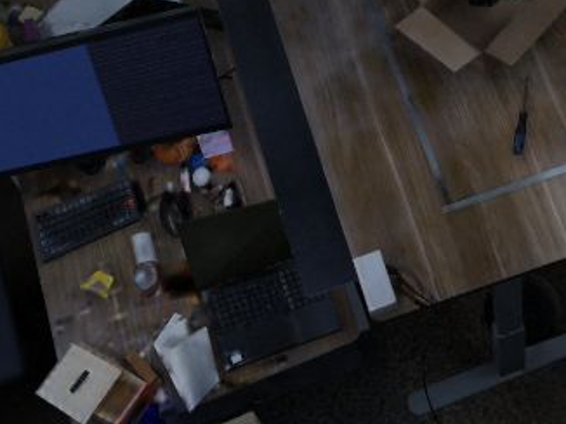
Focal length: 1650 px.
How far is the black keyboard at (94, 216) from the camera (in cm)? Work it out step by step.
Physical size: about 26.9 cm
Endpoints: (36, 239), (136, 201)
Size in pixels = sqrt((136 - 36)^2 + (239 - 201)^2) = 107 px
Distance = focal length * physical size / size in pixels = 1650 * 26.9 / 107 = 414.8 cm
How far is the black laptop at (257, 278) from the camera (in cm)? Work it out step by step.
Physical size: about 37.4 cm
Endpoints: (232, 208), (284, 350)
Size in pixels = sqrt((284 - 232)^2 + (350 - 208)^2) = 151 px
Distance = focal length * physical size / size in pixels = 1650 * 37.4 / 151 = 408.7 cm
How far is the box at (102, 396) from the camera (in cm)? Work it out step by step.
Physical size: about 24.0 cm
Endpoints: (55, 365), (138, 419)
Size in pixels = sqrt((138 - 55)^2 + (419 - 365)^2) = 99 px
Distance = focal length * physical size / size in pixels = 1650 * 24.0 / 99 = 400.0 cm
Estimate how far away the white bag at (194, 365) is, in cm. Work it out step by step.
Physical size: about 21.7 cm
Endpoints: (171, 318), (208, 392)
Size in pixels = sqrt((208 - 171)^2 + (392 - 318)^2) = 83 px
Distance = focal length * physical size / size in pixels = 1650 * 21.7 / 83 = 431.4 cm
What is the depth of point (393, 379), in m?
4.800
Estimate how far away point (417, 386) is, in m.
4.788
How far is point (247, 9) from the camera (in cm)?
257.8
